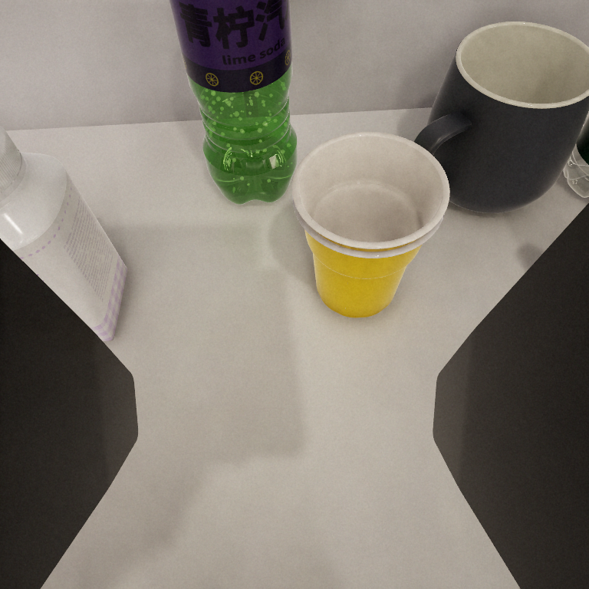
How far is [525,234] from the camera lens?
327mm

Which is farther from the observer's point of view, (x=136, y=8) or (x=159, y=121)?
(x=159, y=121)

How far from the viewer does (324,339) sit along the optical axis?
292 millimetres

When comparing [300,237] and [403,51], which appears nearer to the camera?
[300,237]

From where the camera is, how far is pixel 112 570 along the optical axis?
0.233 metres

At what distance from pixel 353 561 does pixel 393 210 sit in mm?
181

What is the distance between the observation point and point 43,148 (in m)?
0.384

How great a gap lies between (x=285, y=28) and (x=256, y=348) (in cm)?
17.2

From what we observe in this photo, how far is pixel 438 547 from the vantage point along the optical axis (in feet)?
0.766

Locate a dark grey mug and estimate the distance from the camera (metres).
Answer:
(507, 116), 0.267 metres

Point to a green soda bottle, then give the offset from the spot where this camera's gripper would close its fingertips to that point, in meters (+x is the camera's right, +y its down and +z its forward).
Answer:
[235,37], offset (-0.026, -0.141, 0.151)

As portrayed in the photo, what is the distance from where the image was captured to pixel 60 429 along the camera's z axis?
58 mm

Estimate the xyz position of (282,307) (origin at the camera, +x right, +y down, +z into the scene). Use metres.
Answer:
(-0.007, 0.008, 0.304)

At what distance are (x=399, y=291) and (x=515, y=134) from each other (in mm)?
110

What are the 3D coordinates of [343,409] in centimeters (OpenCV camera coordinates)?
(2.7, 6.3, 27.0)

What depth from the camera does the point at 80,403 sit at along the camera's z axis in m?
0.062

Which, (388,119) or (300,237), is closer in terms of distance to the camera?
(300,237)

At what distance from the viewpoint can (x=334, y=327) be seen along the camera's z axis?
29.6 centimetres

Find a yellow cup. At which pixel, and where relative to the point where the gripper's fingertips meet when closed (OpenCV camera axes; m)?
(371, 219), offset (0.048, -0.063, 0.211)
